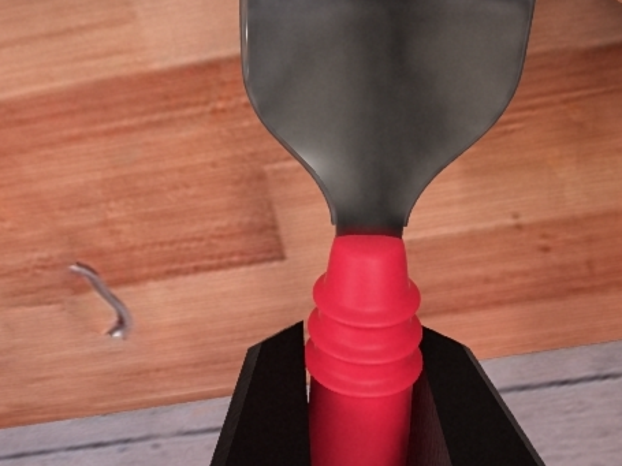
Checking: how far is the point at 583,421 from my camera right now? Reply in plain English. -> Depth: 19.6 cm.
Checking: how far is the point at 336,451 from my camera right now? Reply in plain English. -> Depth: 9.9 cm.
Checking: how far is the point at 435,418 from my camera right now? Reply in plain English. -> Depth: 9.0 cm.
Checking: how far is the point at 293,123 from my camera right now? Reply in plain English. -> Depth: 8.5 cm.
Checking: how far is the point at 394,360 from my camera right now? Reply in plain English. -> Depth: 9.0 cm.
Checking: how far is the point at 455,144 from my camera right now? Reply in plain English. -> Depth: 8.6 cm.
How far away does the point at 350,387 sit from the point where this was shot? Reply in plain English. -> Estimated at 9.2 cm.
